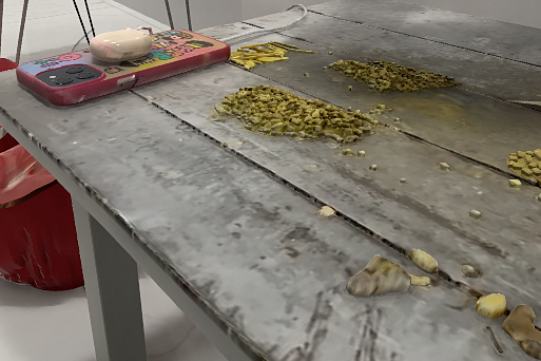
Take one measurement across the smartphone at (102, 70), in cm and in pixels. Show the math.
True span ≈ 16.0 cm
Edges: (27, 88), (227, 43)
Apparent span = √((227 − 27)² + (88 − 43)²) = 205 px
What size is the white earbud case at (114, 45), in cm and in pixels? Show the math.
True span ≈ 4.7 cm
Edges: (89, 51), (151, 38)
Apparent span = √((151 − 89)² + (51 − 38)²) = 63 px
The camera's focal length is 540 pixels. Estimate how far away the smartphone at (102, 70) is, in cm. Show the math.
Depth = focal length × true span ÷ apparent span = 540 × 16.0 ÷ 205 = 42.1 cm
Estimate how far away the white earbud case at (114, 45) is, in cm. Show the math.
Depth = focal length × true span ÷ apparent span = 540 × 4.7 ÷ 63 = 40.3 cm
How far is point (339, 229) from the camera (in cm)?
23.6
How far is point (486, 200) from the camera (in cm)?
25.6
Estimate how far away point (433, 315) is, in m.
0.190
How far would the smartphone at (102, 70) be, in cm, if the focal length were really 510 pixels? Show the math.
Depth = focal length × true span ÷ apparent span = 510 × 16.0 ÷ 205 = 39.8 cm
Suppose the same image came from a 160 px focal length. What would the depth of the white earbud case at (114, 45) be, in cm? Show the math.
Depth = focal length × true span ÷ apparent span = 160 × 4.7 ÷ 63 = 11.9 cm
